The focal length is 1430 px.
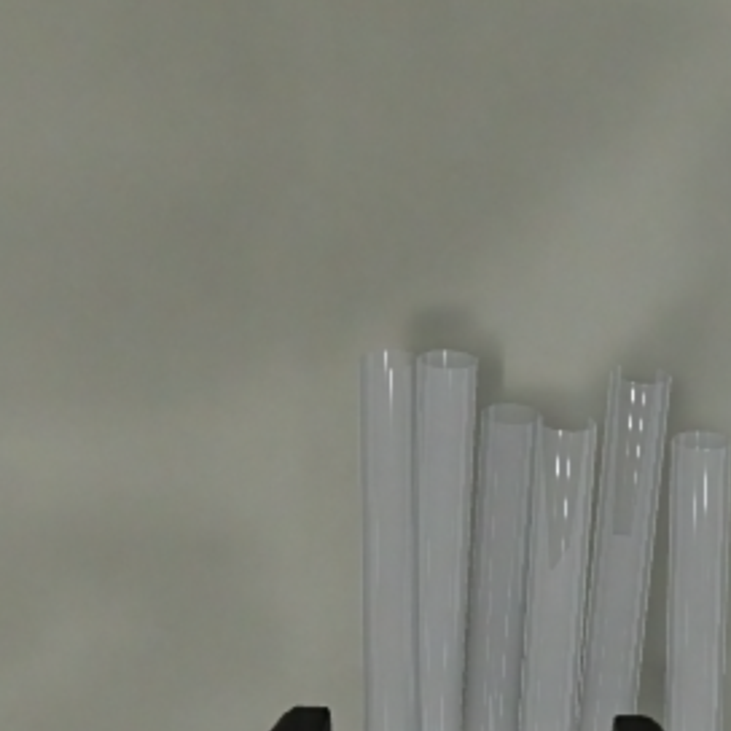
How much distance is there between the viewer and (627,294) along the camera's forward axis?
13.4 cm

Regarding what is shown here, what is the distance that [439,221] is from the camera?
5.26 inches

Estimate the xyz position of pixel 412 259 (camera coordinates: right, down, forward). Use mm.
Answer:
(5, -10, 135)

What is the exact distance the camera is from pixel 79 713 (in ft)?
0.507

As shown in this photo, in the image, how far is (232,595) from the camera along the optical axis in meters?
0.148

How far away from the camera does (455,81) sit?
0.129 meters

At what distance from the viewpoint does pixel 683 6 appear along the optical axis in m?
0.125

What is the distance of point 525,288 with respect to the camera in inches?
5.30

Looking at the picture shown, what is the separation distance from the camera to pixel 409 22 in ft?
0.420

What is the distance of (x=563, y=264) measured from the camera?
134mm
